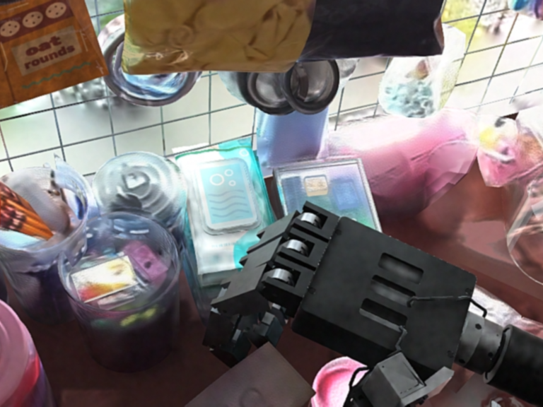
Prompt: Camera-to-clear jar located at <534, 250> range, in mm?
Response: 997 mm

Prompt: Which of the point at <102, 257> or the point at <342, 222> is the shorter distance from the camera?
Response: The point at <342, 222>

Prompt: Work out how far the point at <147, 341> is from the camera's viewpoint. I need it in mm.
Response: 882 mm

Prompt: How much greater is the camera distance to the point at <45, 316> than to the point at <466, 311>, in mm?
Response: 300 mm

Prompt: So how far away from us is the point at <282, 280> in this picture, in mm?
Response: 624 mm

